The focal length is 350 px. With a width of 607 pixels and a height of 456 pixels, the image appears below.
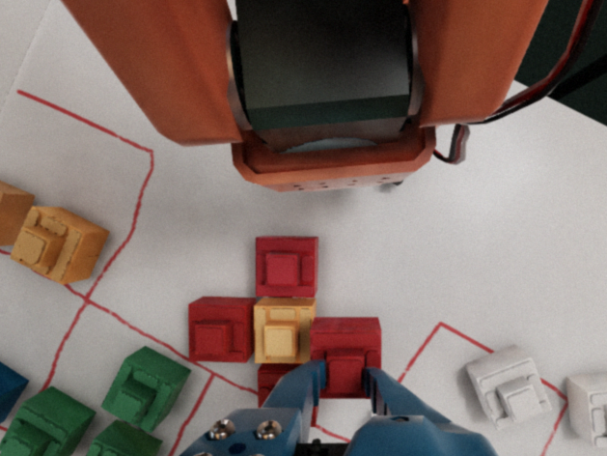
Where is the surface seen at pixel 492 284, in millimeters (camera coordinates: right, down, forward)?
(112, 33, 190)

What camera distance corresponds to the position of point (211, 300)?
203 millimetres

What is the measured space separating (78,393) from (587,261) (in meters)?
0.317

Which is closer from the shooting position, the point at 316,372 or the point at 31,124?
the point at 316,372

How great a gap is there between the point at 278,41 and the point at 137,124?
0.181m

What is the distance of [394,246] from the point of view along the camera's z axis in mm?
198

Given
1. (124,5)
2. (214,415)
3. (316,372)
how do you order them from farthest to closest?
(214,415) → (316,372) → (124,5)

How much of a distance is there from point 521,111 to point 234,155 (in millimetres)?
176

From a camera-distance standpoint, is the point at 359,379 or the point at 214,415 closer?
the point at 359,379

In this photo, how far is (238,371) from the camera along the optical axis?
0.214 m

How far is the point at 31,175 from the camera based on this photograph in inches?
9.00

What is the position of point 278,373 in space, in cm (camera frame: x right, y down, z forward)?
(-1.2, 8.0, 18.9)

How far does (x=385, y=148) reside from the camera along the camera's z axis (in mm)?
87

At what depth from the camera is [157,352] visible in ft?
0.725

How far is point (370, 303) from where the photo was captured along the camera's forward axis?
0.660 ft

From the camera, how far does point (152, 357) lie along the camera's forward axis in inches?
8.39

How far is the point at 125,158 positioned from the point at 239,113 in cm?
17.6
